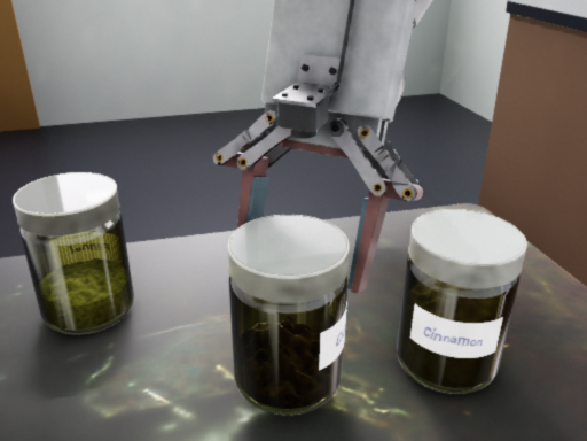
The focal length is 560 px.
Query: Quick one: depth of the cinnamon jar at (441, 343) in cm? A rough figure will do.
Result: From the lens, the cinnamon jar at (441, 343) is about 39 cm away.
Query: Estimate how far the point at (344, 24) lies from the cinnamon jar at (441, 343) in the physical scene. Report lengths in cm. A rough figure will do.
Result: The estimated distance from the point at (344, 24) to the cinnamon jar at (441, 343) is 22 cm.
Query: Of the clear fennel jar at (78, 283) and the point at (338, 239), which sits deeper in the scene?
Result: Of the clear fennel jar at (78, 283) and the point at (338, 239), the more distant from the viewpoint is the clear fennel jar at (78, 283).
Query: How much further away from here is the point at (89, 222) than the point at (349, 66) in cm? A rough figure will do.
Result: Behind the point at (349, 66), at a greater camera distance, sits the point at (89, 222), by 8 cm.
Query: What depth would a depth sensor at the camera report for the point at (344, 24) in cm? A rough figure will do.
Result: The distance between the lens and the point at (344, 24) is 34 cm.
